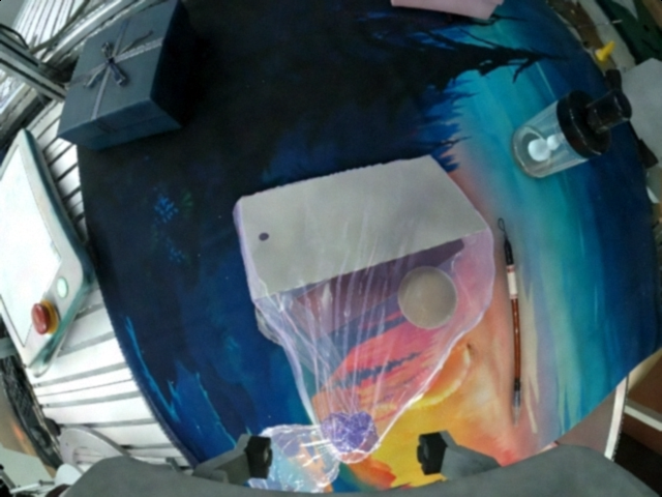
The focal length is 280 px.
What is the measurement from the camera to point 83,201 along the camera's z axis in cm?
27.1

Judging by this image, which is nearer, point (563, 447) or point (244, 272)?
point (563, 447)

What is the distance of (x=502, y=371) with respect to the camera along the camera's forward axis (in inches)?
10.40

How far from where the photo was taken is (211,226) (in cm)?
26.9

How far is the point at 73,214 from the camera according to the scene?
272mm

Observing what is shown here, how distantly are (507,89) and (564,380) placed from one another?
389mm

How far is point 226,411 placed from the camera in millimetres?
265

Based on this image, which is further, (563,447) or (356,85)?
(356,85)

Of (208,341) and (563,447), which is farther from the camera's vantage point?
(208,341)

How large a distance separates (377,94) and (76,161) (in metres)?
0.411

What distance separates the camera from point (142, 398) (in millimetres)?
265

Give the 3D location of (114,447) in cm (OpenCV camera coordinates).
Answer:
(-31.6, 29.0, 25.5)

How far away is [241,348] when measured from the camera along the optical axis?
26.6cm

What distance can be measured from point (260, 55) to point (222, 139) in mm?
115

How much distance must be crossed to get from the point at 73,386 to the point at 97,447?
4.06 inches

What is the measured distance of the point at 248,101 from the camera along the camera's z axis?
27.2 centimetres

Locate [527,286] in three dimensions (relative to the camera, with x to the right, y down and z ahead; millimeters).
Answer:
(221, 43, 266)
